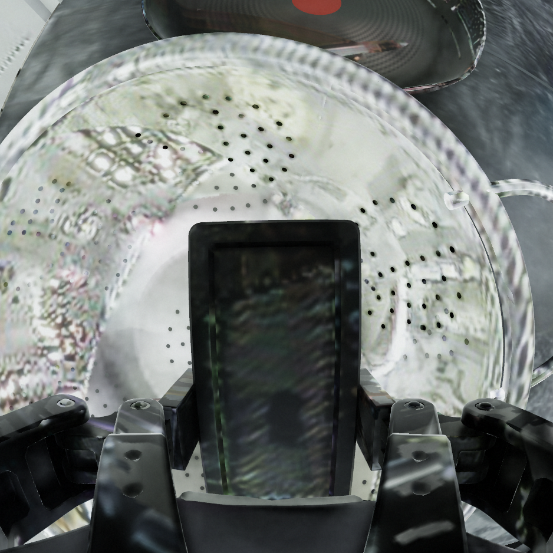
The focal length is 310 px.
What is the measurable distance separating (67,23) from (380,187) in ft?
1.188

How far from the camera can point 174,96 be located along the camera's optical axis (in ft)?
0.328

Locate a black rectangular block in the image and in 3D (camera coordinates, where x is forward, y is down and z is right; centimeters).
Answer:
(253, 319), at (9.2, 1.3, -0.7)

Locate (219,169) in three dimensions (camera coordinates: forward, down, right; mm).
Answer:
(150, -55, -30)

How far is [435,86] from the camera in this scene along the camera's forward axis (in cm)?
14.1

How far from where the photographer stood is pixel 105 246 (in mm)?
161

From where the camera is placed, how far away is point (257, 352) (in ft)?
0.300

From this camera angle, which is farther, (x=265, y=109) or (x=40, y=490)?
(x=265, y=109)

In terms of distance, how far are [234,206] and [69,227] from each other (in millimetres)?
93

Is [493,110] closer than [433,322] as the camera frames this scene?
No

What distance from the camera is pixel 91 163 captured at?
118 millimetres

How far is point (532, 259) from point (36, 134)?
31.6cm

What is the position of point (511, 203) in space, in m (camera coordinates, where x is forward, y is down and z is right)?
(0.187, -0.057, 0.183)

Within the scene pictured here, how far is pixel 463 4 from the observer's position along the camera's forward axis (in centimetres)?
15.4

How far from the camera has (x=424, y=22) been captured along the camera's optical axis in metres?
0.182

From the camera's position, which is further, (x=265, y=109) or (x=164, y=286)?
(x=164, y=286)

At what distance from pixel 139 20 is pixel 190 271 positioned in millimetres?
271

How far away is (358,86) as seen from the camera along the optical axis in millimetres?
77
